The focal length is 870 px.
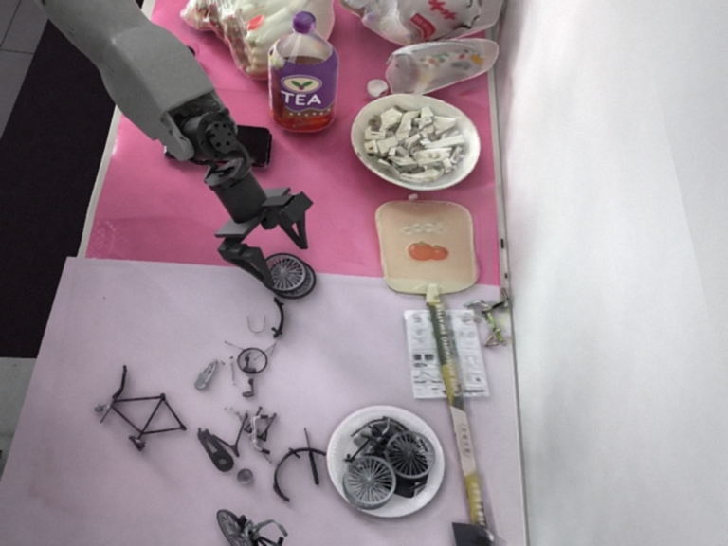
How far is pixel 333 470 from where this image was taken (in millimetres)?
1067

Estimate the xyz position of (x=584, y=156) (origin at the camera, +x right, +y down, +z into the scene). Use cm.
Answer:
(25.4, -13.4, 99.8)

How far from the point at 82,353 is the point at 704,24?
0.832 meters

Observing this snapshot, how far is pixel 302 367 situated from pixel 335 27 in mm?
706

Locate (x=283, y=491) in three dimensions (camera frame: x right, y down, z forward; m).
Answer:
(-0.098, 0.267, 1.057)

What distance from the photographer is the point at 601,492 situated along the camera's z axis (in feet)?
2.757

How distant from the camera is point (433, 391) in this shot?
3.807ft

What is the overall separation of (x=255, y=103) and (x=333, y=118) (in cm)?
13.5

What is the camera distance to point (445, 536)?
3.439 feet

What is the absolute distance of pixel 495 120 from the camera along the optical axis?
58.36 inches

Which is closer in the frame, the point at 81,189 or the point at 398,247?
the point at 398,247

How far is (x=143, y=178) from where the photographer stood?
1.315 m

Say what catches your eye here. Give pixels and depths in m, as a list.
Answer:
- translucent container (417, 66): 1.428 m
- model wheel (282, 269): 1.241 m
- tea bottle (312, 63): 1.289 m
- off-white elongated chunk (422, 161): 1.355 m
- beige fly swatter (413, 253): 1.291 m
- instruction sheet (427, 366): 1.182 m

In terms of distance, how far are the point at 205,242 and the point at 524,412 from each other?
0.513m

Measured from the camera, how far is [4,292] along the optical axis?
79.33 inches

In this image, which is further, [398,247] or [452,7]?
[452,7]

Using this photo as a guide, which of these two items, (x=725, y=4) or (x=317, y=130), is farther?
(x=317, y=130)

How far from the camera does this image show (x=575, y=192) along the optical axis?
40.01 inches
